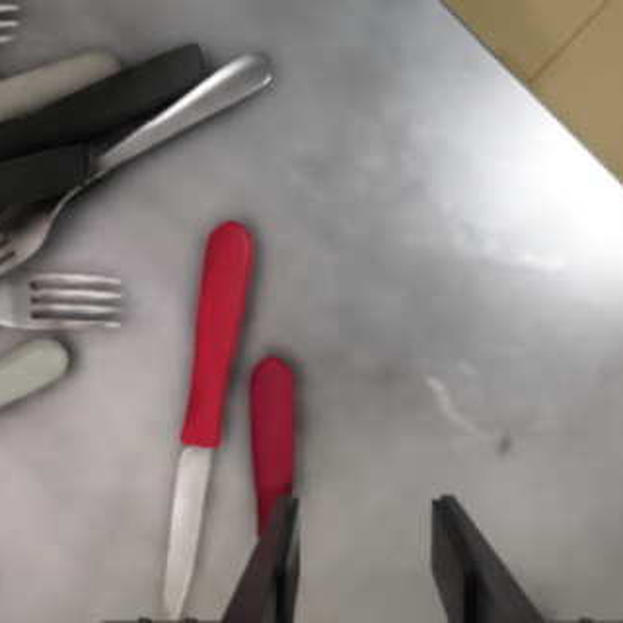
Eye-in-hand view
Before approaching the red handled knife at (271, 396), the arm must first move 3.7 cm left and 3.0 cm up.
The steel fork at (37, 213) lies roughly 18.2 cm from the fingertips.
In the photo, the spot at (485, 100) is found to the right of the gripper.
